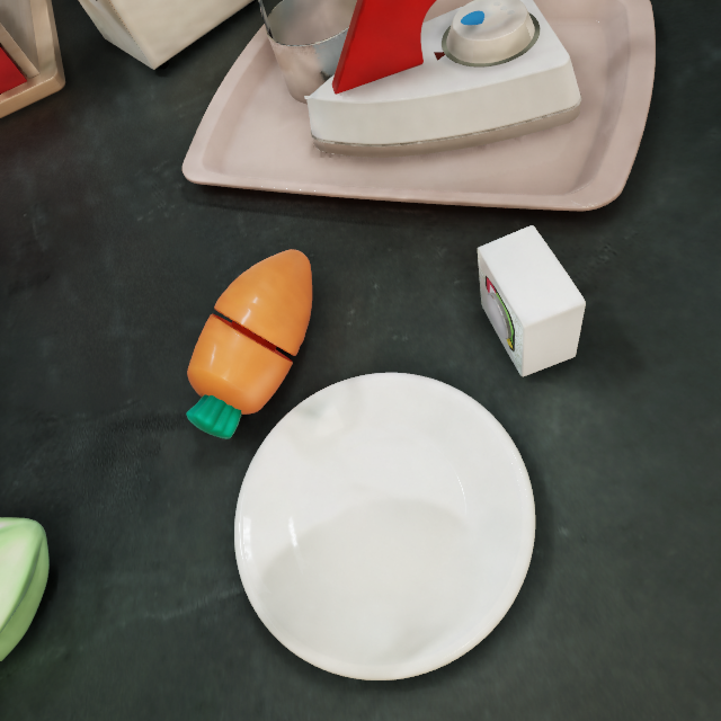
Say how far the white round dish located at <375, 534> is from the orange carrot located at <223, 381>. Around 7.4 centimeters.
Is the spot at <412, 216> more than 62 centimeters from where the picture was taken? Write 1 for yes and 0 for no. 0
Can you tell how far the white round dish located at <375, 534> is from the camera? The depth is 19.3 centimeters.
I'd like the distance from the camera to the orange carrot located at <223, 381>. The camera is 20.2 centimeters from the orange carrot located at <223, 381>.
